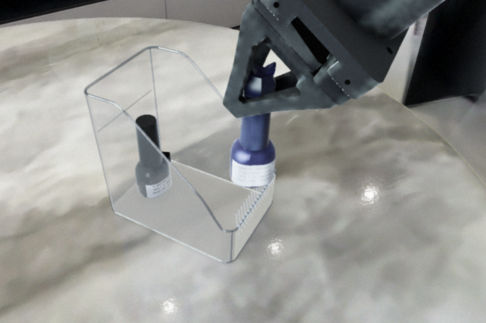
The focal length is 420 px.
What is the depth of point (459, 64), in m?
1.071
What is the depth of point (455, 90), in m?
1.088
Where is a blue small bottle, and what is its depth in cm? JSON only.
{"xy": [262, 165], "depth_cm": 29.2}
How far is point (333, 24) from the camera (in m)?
0.175
